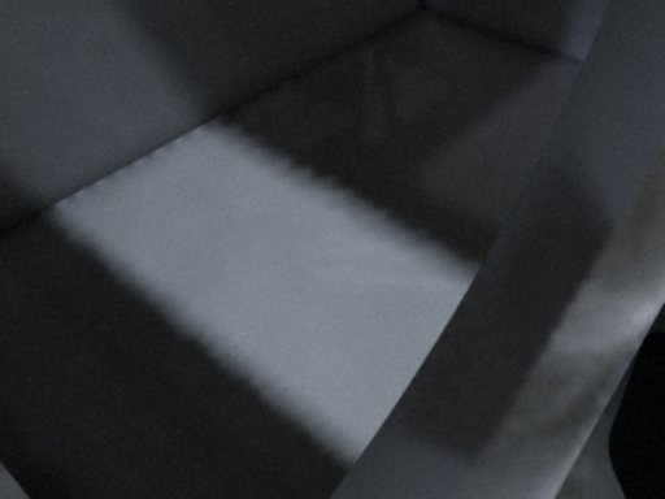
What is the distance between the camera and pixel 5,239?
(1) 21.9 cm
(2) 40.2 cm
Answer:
2
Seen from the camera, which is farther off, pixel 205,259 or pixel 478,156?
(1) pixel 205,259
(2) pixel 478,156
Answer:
2
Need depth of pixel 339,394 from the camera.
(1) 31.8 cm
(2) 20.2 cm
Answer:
1
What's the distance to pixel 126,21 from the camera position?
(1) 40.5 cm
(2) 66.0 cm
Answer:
1
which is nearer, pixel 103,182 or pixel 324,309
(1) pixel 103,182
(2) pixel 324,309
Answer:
2
